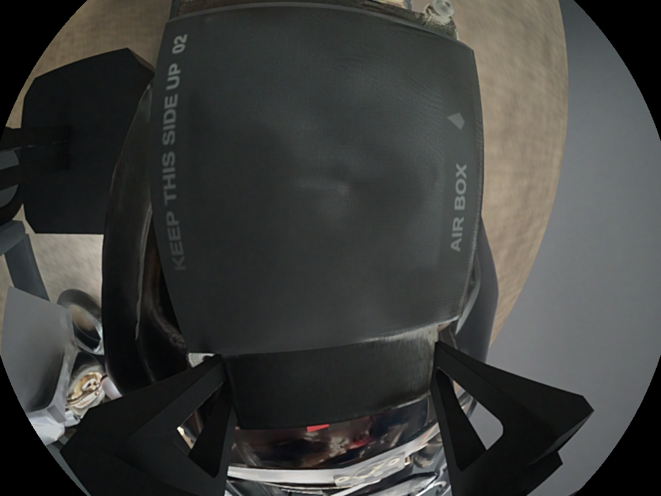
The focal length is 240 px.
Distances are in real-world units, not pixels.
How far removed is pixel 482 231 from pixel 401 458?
0.783 ft

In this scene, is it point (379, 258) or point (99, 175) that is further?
point (99, 175)

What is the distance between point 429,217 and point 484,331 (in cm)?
20.6

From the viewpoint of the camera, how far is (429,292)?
0.278 ft

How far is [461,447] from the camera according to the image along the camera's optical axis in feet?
0.200

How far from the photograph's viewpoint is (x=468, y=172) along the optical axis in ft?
0.246

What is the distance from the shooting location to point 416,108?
6.5 cm

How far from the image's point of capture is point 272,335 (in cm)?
7.6

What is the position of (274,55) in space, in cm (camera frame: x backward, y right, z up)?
(-5.3, -1.7, 5.6)

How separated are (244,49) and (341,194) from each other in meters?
0.055

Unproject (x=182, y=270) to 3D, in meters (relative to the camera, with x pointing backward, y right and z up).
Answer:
(-0.064, -0.046, -0.007)

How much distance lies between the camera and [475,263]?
200 mm

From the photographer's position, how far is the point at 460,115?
0.069 metres

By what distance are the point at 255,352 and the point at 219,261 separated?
36mm

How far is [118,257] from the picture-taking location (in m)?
0.125

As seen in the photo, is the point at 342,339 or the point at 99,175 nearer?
the point at 342,339

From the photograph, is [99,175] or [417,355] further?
[99,175]
